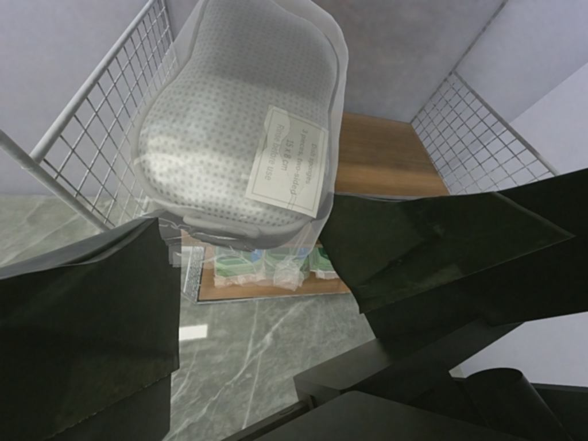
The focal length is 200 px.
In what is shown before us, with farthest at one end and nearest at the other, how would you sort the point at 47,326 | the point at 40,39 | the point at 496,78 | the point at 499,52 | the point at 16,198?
the point at 16,198 > the point at 496,78 > the point at 499,52 > the point at 40,39 > the point at 47,326

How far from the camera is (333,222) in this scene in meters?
0.10

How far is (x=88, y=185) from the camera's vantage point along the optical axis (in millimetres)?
361

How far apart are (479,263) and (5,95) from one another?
17.32 inches

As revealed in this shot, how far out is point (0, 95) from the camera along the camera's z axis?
225 mm

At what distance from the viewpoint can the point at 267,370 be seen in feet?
1.02

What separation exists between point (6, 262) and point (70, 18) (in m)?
0.36

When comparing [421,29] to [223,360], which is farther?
[223,360]

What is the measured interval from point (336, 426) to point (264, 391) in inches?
14.30

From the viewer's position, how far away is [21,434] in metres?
0.02

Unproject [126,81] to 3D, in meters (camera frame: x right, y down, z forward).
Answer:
(-0.102, -0.085, 0.120)

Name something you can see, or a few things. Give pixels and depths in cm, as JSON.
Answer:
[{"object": "shelf", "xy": [387, 161], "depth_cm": 22.9}, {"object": "grey wrapped pack", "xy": [232, 173], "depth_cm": 7.3}]

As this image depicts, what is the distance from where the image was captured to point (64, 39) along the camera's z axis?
191 mm

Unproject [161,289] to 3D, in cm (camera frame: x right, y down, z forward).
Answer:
(-4.1, 2.1, 6.1)

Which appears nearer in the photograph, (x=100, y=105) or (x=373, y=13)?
(x=100, y=105)

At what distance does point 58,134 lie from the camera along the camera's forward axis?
0.250 ft

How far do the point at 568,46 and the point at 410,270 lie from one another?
0.43m

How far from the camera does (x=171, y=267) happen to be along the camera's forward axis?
7.4 cm
